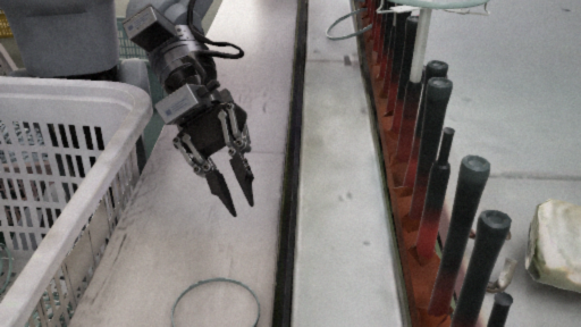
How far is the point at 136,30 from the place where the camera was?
617 mm

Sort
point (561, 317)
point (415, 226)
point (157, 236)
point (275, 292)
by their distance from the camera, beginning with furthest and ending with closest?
point (157, 236), point (275, 292), point (415, 226), point (561, 317)

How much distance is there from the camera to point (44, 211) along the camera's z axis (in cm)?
105.1

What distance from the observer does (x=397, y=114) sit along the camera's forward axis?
613 mm

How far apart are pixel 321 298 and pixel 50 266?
29.6 centimetres

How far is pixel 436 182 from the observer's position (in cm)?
41.6

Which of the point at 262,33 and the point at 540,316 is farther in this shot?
the point at 262,33

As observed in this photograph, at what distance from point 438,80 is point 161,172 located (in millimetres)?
615

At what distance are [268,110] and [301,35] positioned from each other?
0.48m

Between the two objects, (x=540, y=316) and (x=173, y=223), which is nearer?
(x=540, y=316)

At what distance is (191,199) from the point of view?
34.27 inches

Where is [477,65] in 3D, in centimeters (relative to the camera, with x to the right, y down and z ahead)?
(29.4, -15.5, 84.9)

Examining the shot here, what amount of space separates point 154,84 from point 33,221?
1.46 metres

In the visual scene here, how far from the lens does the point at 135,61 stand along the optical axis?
1125 millimetres

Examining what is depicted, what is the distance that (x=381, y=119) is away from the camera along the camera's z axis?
0.67 metres

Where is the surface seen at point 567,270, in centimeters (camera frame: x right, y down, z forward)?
(21.8, 8.4, 42.4)

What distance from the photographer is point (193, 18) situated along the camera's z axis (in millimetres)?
700
